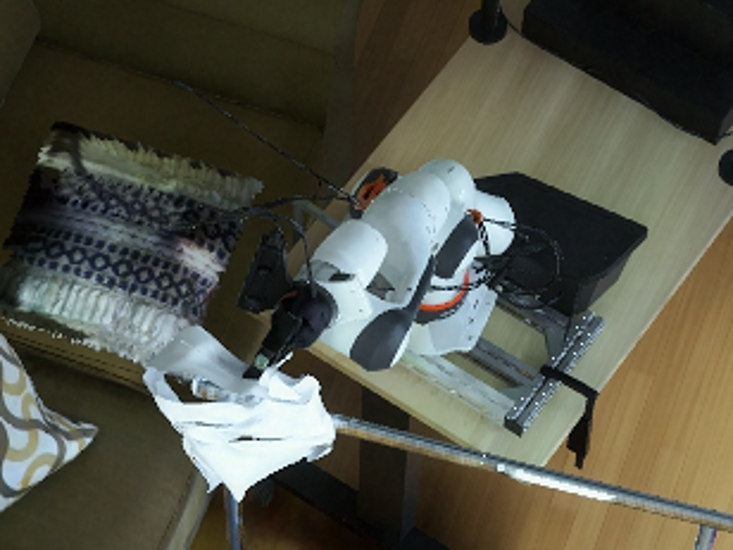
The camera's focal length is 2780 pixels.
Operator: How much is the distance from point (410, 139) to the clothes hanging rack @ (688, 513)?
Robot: Roughly 157 cm.
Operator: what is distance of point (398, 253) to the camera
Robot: Roughly 416 cm.
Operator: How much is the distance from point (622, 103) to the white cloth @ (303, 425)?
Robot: Roughly 167 cm.
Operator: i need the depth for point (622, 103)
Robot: Roughly 531 cm.
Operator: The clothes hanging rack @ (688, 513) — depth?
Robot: Roughly 384 cm.
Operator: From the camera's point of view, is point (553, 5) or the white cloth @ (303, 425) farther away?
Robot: Point (553, 5).
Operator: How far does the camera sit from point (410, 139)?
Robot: Roughly 525 cm.
